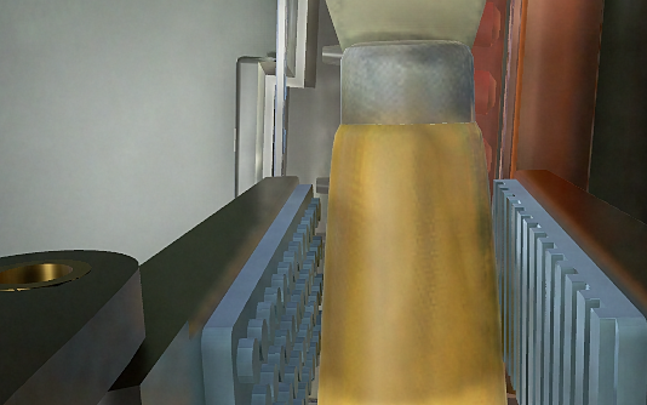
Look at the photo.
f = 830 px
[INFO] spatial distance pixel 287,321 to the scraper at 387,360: 3 cm
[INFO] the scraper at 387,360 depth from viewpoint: 10 cm
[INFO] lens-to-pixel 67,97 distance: 15 cm
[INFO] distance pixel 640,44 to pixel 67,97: 10 cm
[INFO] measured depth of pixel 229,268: 7 cm
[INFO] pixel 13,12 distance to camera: 15 cm
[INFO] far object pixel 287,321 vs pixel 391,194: Pixel 391,194
